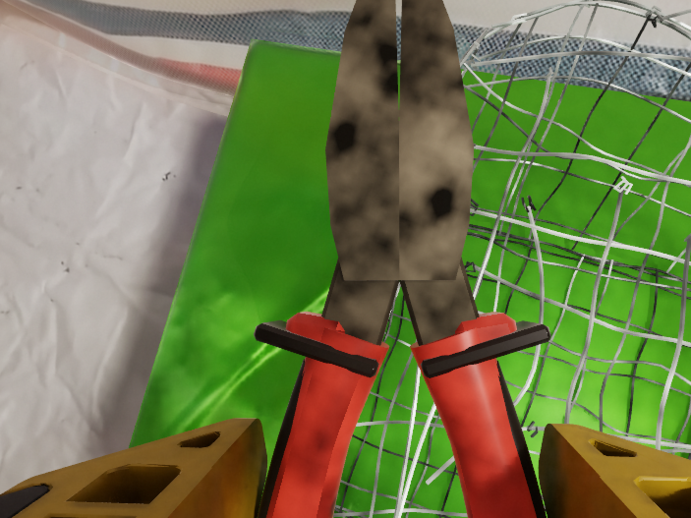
> From this vantage point, how far off is pixel [442, 344]?
a. 3.2 inches
b. 6.9 inches
a. 3.2 inches
> Depth of pixel [159, 45] from the viewer?
a. 11.1 inches
b. 18.6 inches
c. 31.2 inches
c. 31.2 inches
> Please report how much more distance separates the camera from pixel [115, 45] than from pixel [186, 483].
a. 63.3 inches
b. 14.7 inches
c. 30.5 inches
d. 7.1 inches
c. 30.5 inches
